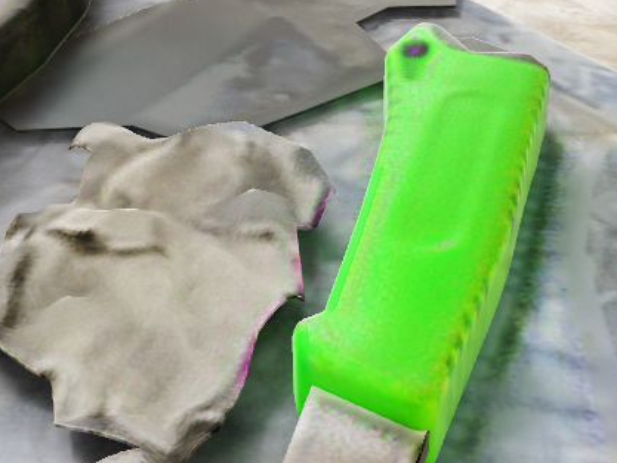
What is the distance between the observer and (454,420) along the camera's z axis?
0.685 feet

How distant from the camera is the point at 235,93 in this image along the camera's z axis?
0.960 ft

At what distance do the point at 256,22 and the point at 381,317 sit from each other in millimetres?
137

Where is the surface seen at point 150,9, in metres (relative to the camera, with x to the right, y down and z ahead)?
(-0.040, -0.057, 0.329)

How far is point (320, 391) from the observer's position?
0.20 metres

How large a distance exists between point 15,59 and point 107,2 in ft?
0.18

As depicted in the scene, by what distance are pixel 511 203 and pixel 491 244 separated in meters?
0.01

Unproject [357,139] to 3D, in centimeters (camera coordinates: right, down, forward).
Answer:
(1.1, -2.0, 28.0)

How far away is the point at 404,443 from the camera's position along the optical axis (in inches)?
7.44

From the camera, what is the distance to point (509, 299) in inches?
9.21

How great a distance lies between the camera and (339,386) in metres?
0.20

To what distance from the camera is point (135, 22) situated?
0.32 meters

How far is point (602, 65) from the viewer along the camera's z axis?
30.7cm

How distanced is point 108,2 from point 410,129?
0.400ft
